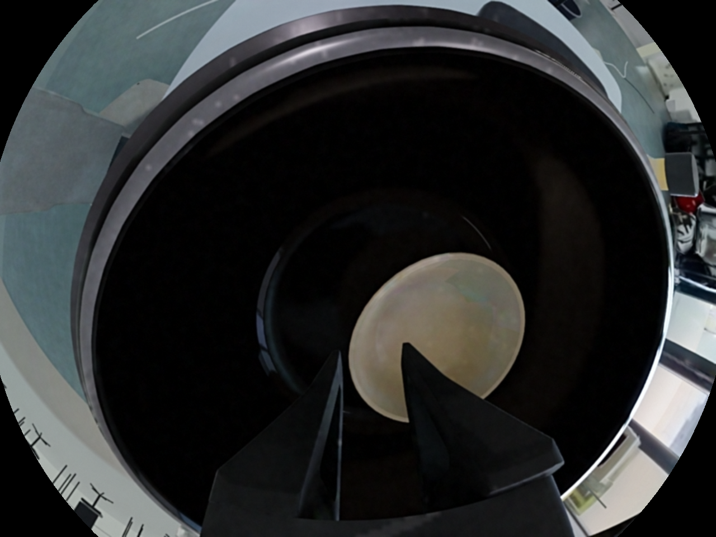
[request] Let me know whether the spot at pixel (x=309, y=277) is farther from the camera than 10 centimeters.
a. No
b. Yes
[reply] b
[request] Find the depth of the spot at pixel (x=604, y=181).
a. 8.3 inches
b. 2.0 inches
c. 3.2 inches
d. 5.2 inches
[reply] b
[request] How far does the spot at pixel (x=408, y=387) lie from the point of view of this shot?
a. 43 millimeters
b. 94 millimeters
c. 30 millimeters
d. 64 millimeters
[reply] b
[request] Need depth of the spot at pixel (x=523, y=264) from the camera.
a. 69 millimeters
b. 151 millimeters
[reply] b
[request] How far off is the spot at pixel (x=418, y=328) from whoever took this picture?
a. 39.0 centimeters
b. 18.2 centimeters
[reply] b
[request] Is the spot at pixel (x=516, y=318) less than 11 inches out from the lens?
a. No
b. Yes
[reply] b
